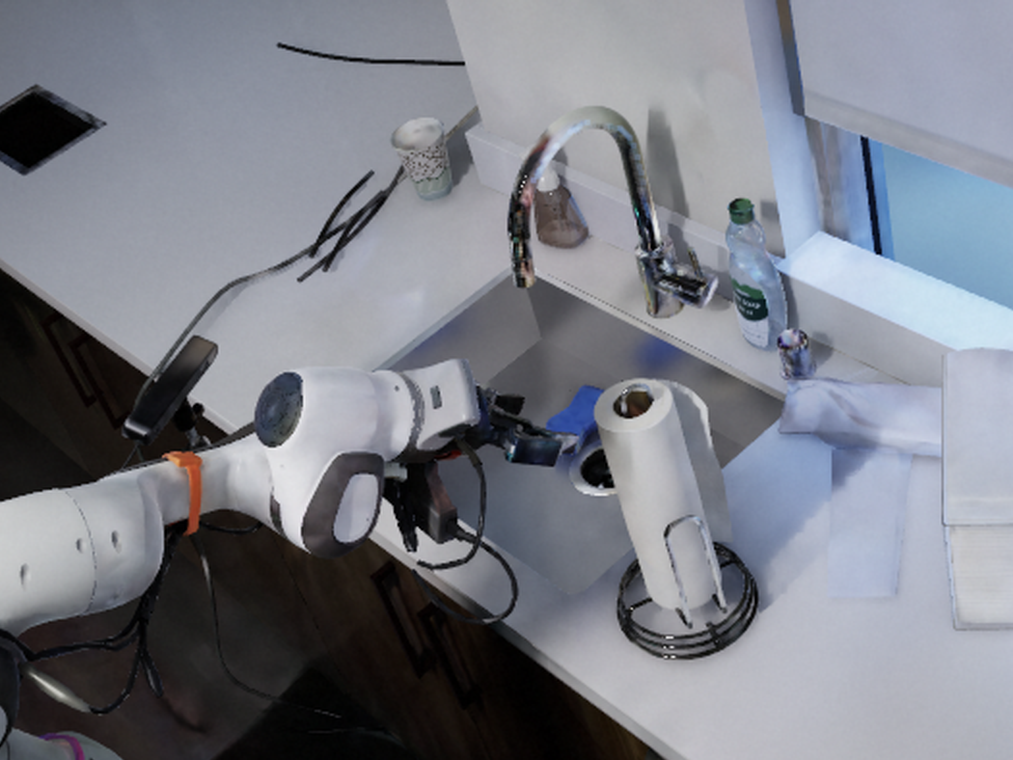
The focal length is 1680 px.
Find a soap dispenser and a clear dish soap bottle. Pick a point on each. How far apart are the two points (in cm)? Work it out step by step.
Soap dispenser: pixel (572, 228), depth ~ 250.3 cm
Clear dish soap bottle: pixel (747, 261), depth ~ 216.1 cm
Gap across the image ~ 21.9 cm
Depth gap = 250.3 - 216.1 = 34.2 cm
Straight-line distance = sqrt(gap across the image**2 + depth gap**2) = sqrt(21.9**2 + 34.2**2) = 40.6 cm
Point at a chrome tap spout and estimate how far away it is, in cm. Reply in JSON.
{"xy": [643, 203], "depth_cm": 224.2}
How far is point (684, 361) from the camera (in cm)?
235.3
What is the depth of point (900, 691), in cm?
181.3
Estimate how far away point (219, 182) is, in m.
2.92
